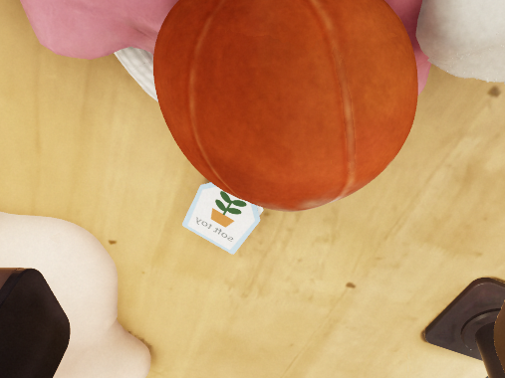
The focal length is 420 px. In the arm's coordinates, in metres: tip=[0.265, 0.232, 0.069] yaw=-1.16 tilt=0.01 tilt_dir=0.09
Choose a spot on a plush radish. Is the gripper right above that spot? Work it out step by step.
Plush radish: pixel (335, 107)
Spot straight below the gripper: (288, 174)
Gap right in the picture: about 0.011 m
Gap up in the picture: about 0.018 m
Picture right, in the arm's axes = (cos(yaw), sin(yaw)) = (cos(-1.16), sin(-1.16)) = (0.399, -0.917)
Picture up, in the arm's axes = (-sin(yaw), cos(yaw)) = (0.917, 0.399)
Move = gap right * picture right + gap up * picture up = 0.011 * (0.399, -0.917) + 0.018 * (0.917, 0.399) = (0.021, -0.003) m
Goal = tip + move = (0.265, 0.232) + (0.021, -0.003) = (0.286, 0.229) m
Length of the move = sqrt(0.021^2 + (-0.003)^2) = 0.021 m
Lined up (within 0.02 m)? 0.021 >= 0.02, so no
